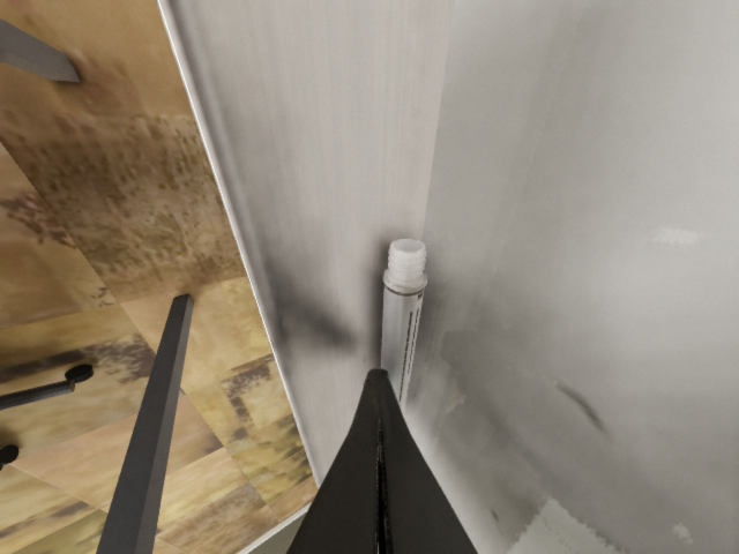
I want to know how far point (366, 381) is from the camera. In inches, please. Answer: About 3.3 in from the camera.
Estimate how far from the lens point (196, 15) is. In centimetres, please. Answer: Close to 3.7 cm.
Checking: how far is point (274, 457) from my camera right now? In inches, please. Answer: 59.7 in, roughly.
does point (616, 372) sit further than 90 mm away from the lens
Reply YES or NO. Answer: NO
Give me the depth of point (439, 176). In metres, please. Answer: Around 0.065 m.
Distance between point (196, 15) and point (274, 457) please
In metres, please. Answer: Close to 2.045 m.
